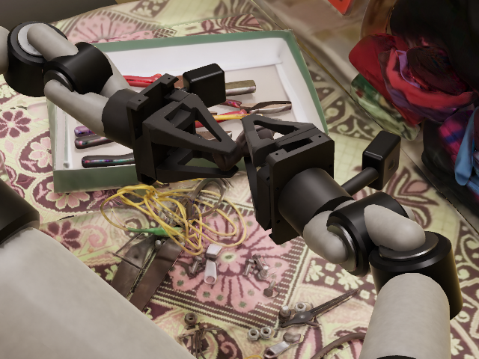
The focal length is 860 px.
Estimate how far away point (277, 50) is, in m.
1.284
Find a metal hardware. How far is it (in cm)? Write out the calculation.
Pixel: (287, 336)
Opposite edges: (264, 354), (298, 333)
Apparent size = sqrt((298 - 264)**2 + (354 - 333)**2) = 40 px
Actual size ~ 4.5 cm
Depth = focal length * actual size / apparent size = 860 * 4.5 / 40 = 96.8 cm
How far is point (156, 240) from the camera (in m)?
1.037
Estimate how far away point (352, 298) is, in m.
1.004
